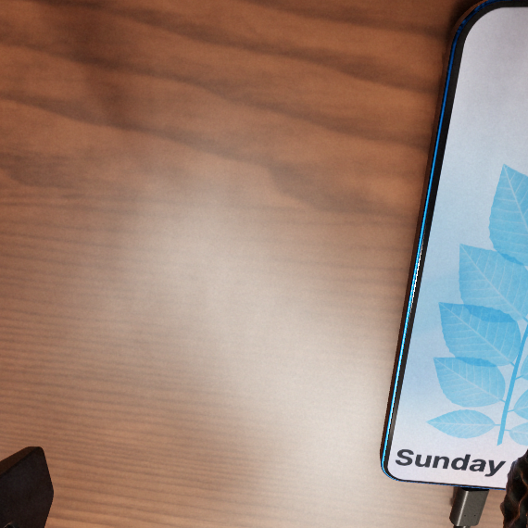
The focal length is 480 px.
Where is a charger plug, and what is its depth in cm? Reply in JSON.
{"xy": [464, 519], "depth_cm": 19.8}
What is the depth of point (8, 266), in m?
0.162
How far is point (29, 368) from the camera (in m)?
0.185
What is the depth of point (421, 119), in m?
0.127
